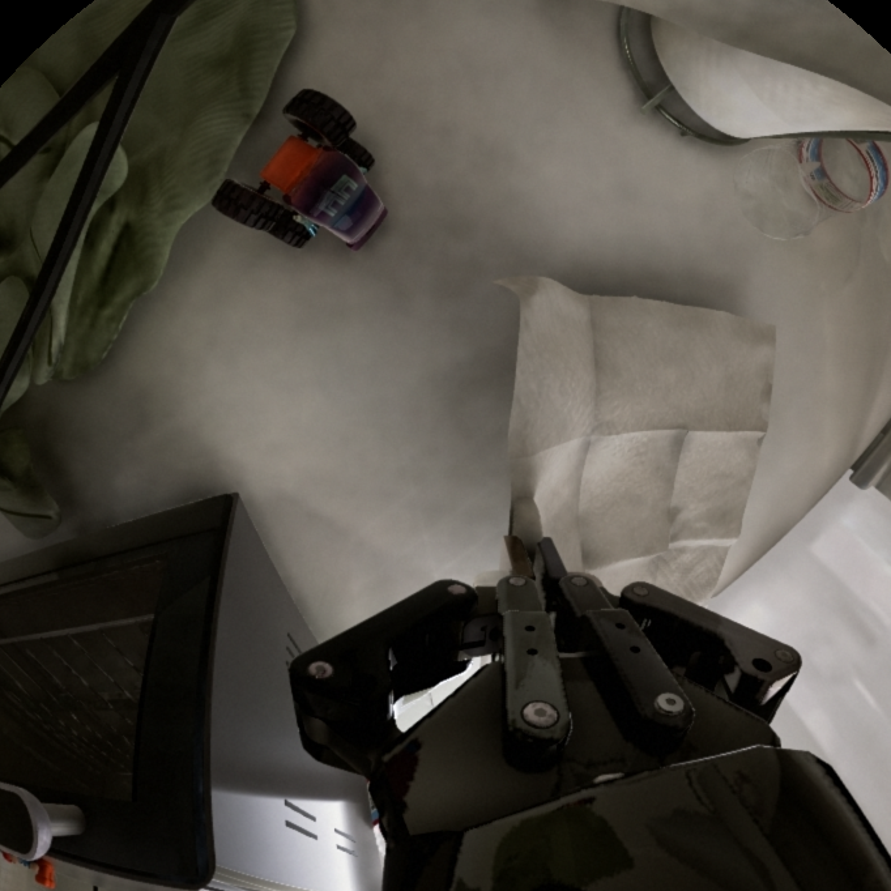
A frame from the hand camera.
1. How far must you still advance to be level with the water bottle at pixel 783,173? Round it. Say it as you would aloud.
Three centimetres.
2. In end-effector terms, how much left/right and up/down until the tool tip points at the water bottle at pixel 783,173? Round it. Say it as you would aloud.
Right fifteen centimetres / up twenty centimetres.
